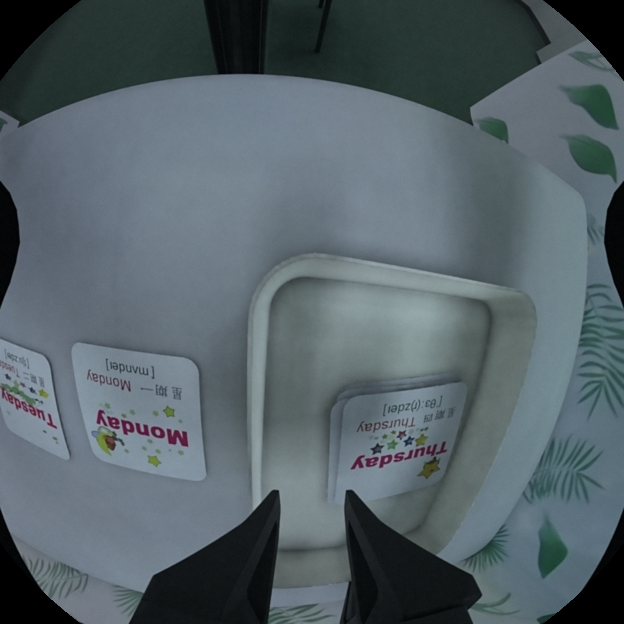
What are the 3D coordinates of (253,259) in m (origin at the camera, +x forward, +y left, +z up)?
(0.144, 0.033, 0.029)

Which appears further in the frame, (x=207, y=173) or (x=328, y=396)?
(x=328, y=396)

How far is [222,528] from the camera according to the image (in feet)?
0.561

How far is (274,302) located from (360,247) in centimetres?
6.0

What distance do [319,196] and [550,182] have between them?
255 mm

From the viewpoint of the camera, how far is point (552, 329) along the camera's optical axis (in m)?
0.201

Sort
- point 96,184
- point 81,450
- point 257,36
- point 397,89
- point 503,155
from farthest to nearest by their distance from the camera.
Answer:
point 397,89 > point 257,36 > point 503,155 > point 81,450 > point 96,184

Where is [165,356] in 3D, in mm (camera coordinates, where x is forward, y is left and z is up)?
(141, 87, -26)

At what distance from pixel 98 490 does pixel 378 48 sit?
159.5 centimetres

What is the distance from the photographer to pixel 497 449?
15.1cm

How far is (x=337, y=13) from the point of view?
0.707 metres

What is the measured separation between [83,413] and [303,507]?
183mm

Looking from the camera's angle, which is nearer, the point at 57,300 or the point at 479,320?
the point at 57,300

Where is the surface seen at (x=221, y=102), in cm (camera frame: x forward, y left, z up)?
(12.4, 5.6, 13.1)

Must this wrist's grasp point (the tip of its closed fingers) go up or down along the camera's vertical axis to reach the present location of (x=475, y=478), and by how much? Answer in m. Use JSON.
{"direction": "down", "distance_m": 0.053}

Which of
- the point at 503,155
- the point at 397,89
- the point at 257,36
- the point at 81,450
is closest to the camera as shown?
the point at 81,450

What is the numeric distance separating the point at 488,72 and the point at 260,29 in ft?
5.230

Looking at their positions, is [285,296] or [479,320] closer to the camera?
[285,296]

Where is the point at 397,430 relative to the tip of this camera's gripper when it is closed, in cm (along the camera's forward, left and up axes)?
(6.2, -5.8, 0.5)

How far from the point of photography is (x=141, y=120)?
116 millimetres

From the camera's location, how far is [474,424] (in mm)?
179

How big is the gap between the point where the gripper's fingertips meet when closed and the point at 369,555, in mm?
52

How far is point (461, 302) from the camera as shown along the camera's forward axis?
0.169 meters

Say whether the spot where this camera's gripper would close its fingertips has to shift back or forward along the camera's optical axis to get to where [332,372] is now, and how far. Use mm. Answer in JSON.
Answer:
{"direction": "forward", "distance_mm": 56}

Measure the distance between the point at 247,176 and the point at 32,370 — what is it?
218 mm

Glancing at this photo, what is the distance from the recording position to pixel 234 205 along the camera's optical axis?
138mm

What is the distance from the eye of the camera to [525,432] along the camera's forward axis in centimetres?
22.0
